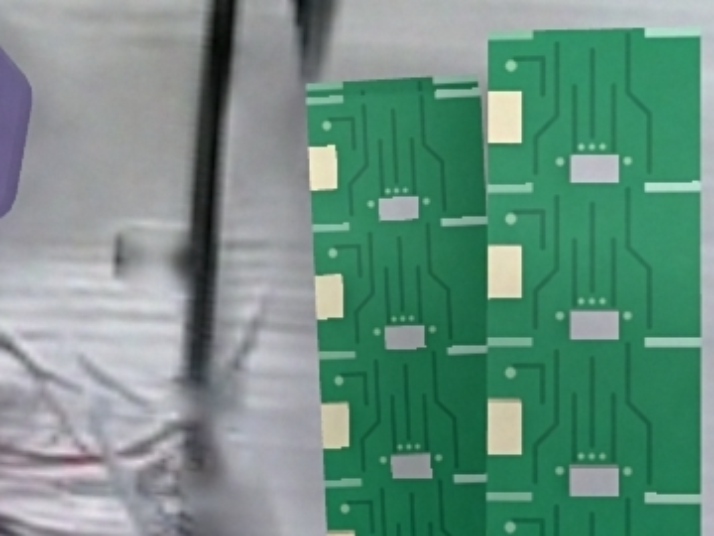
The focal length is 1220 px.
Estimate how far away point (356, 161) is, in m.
0.214
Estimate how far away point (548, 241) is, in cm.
17.8
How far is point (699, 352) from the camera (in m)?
0.176
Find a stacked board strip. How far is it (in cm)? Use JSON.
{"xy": [552, 515], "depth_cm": 17.8}
